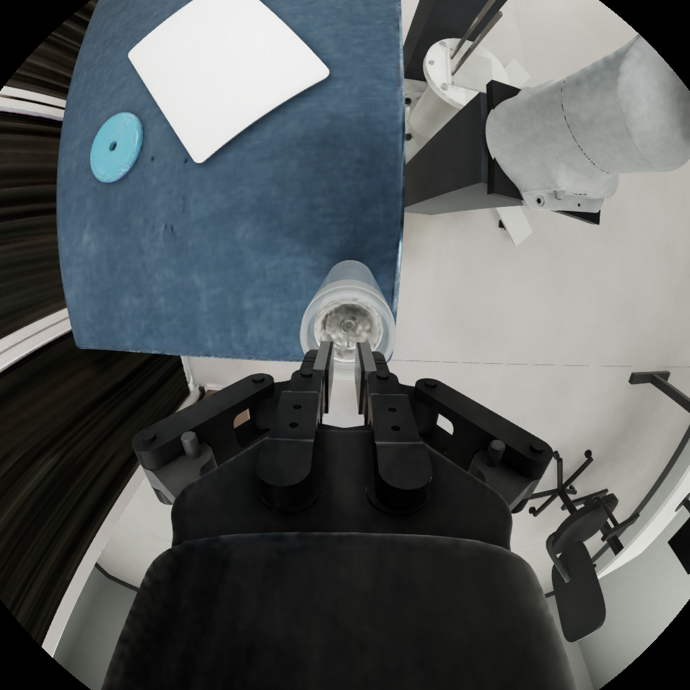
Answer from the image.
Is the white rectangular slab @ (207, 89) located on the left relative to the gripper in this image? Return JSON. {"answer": true}
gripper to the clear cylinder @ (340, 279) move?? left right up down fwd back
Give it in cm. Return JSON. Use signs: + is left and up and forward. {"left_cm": 0.3, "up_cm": 3.2, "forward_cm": 7.4}
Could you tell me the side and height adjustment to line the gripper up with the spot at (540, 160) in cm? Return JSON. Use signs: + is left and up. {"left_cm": -21.1, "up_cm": 16.8}
